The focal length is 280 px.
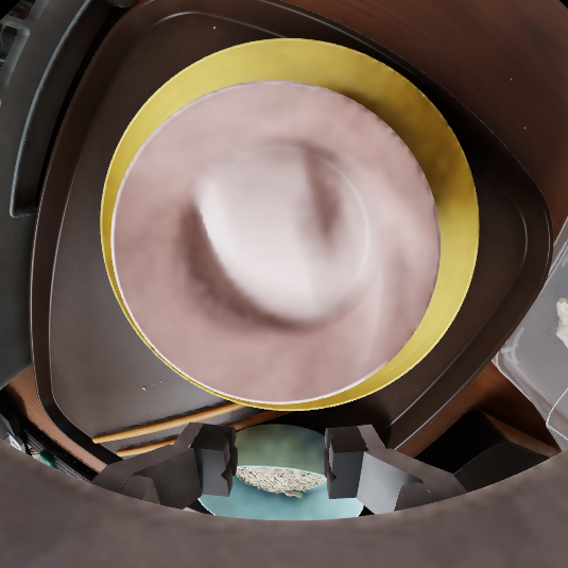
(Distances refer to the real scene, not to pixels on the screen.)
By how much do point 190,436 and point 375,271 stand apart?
0.339 ft

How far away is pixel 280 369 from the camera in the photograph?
12.1 centimetres

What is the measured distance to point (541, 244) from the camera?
112mm

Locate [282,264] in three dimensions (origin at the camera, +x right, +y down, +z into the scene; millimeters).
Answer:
(-1, -9, 135)

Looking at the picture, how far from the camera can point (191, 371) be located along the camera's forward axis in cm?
10.8

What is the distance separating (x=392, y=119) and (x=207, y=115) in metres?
0.084

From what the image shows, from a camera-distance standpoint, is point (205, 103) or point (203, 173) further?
point (203, 173)

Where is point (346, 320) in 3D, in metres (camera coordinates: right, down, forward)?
(0.030, 0.017, 0.129)

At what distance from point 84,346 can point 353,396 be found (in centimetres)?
19.9

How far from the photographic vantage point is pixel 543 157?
0.106 m

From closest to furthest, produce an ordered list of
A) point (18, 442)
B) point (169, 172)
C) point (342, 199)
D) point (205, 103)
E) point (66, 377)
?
point (205, 103) → point (169, 172) → point (342, 199) → point (66, 377) → point (18, 442)

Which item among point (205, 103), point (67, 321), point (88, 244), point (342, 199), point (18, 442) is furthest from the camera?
point (18, 442)

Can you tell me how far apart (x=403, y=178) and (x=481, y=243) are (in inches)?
3.27

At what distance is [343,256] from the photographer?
130mm

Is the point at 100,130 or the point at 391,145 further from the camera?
the point at 100,130

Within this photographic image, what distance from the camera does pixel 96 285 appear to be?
0.155m

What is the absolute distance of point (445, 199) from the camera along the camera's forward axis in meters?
0.115

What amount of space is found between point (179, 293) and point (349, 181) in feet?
0.313

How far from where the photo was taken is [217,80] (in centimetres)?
10.4

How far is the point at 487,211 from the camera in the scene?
0.395ft

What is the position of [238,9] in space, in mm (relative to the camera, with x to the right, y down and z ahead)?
(-24, -142, 90)

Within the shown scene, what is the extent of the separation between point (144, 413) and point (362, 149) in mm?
234

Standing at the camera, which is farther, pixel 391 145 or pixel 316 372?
pixel 316 372
